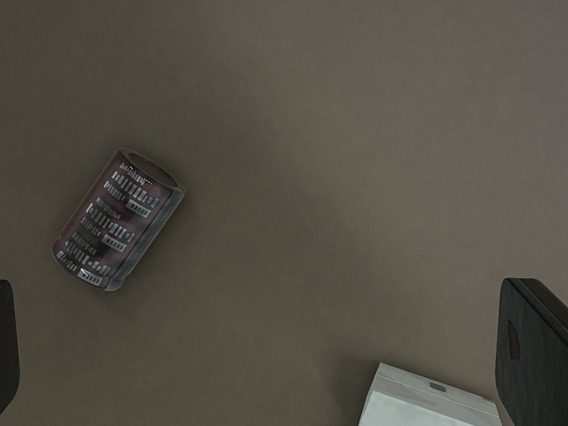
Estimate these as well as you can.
- Tell me how far into the scene the spot at (27,401) sits, measured from the camera. Answer in centimetres.
- 27.9cm
- Tell me how far into the scene the spot at (104,392) sits, measured from the camera. Answer in centimetres.
- 27.2cm
- Tell me how far into the scene the spot at (479,293) sits, measured from the camera. Answer in centimetres.
- 24.0cm
- Tell me how far into the scene the spot at (149,370) sits, measured from the camera. Answer in centimetres.
- 26.8cm
- Tell me how far into the scene the spot at (510,399) sits, measured from the camera. Answer in centimetres.
- 11.2cm
